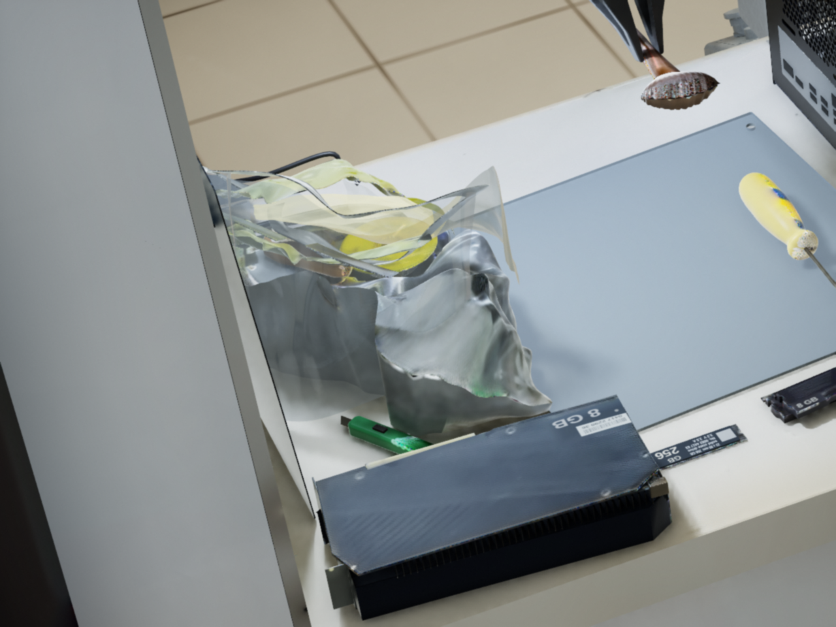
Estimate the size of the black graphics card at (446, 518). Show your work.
Physical span ≈ 24.5 cm
Opposite edges: (331, 550), (654, 461)
Apparent span = √((654 − 331)² + (550 − 461)²) = 335 px
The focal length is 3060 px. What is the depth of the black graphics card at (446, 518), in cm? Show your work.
Distance = focal length × physical span ÷ apparent span = 3060 × 24.5 ÷ 335 = 223.8 cm
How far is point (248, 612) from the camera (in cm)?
214.1
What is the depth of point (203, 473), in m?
2.064
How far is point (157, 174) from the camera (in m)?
1.929
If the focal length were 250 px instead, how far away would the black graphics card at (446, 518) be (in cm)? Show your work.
Distance = focal length × physical span ÷ apparent span = 250 × 24.5 ÷ 335 = 18.3 cm
